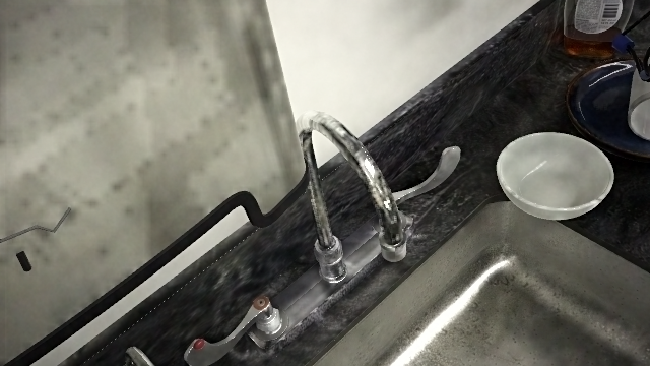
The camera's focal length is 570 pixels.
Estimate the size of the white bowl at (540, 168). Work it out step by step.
Actual span ≈ 13.7 cm
Opposite edges: (497, 175), (614, 175)
Apparent span = 614 - 497 = 117 px
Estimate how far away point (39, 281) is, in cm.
26.2
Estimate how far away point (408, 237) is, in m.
0.74
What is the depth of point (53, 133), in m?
0.23
